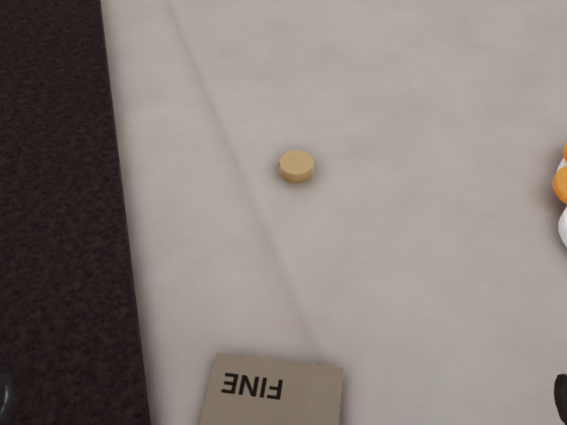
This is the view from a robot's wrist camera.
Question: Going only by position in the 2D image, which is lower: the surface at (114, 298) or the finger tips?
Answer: the finger tips

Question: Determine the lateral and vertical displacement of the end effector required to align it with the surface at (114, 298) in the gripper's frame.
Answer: left 8.6 centimeters; down 3.8 centimeters

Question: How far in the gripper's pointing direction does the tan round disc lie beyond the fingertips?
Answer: 21.3 centimeters

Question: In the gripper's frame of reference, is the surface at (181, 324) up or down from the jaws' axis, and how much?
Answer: down 5.0 centimeters

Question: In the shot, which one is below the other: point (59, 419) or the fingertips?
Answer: point (59, 419)

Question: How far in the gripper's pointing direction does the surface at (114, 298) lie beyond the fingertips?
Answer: 14.6 centimeters

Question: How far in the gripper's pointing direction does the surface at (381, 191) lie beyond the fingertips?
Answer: 21.1 centimeters

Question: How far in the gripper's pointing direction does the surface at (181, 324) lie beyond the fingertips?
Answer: 14.5 centimeters

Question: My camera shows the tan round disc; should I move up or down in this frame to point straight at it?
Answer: up

